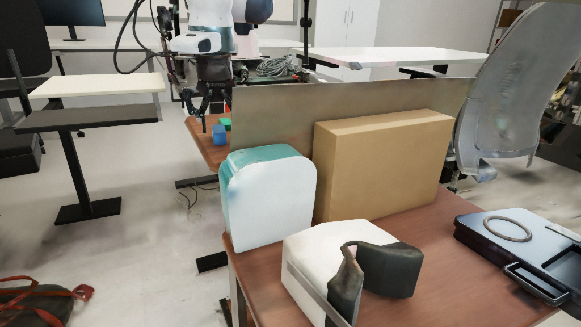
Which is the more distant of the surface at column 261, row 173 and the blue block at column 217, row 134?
the blue block at column 217, row 134
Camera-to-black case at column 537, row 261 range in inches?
21 inches
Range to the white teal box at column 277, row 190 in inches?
22 inches
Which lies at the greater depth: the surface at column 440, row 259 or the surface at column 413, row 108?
the surface at column 413, row 108
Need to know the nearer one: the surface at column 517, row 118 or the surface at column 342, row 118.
the surface at column 342, row 118
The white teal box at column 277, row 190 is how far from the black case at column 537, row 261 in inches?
18 inches
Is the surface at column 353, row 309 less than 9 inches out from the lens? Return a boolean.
false
